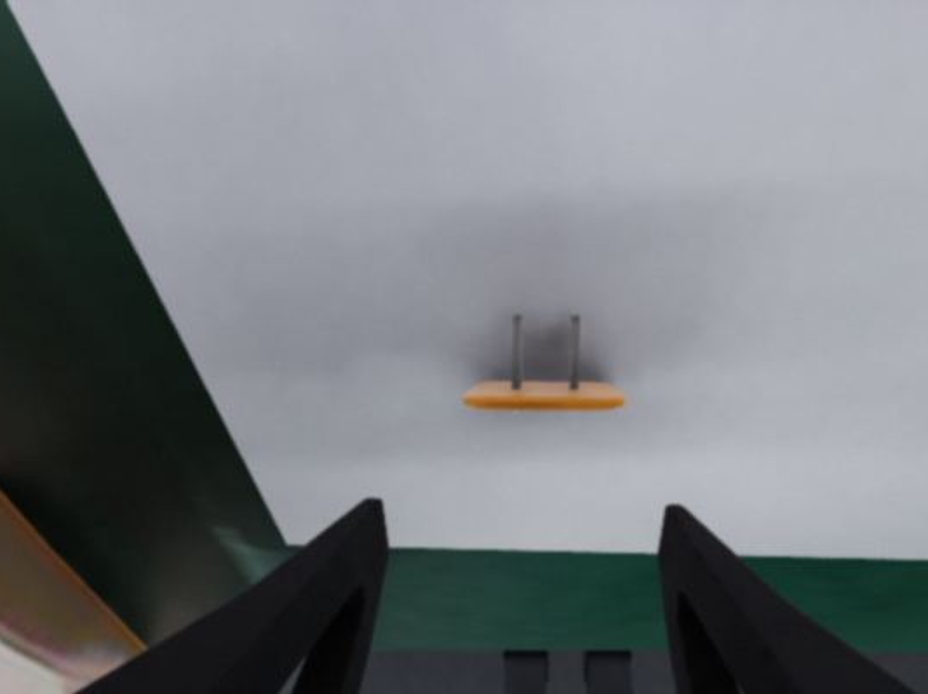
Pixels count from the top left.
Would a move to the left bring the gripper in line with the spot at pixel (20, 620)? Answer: yes
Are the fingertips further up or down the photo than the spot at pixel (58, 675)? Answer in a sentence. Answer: In the photo, the fingertips appear further up.
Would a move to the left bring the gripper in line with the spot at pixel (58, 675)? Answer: yes
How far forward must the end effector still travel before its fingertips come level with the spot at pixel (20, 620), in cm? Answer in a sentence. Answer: The spot at pixel (20, 620) lies ahead of the gripper tips, along the gripper axis, by 3.7 cm.
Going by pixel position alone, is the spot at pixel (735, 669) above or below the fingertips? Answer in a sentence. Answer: The spot at pixel (735, 669) appears below the fingertips in the photo.
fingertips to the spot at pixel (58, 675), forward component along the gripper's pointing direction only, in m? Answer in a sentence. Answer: In the gripper's forward direction, the gap from the tips to the spot at pixel (58, 675) measures 0.039 m.
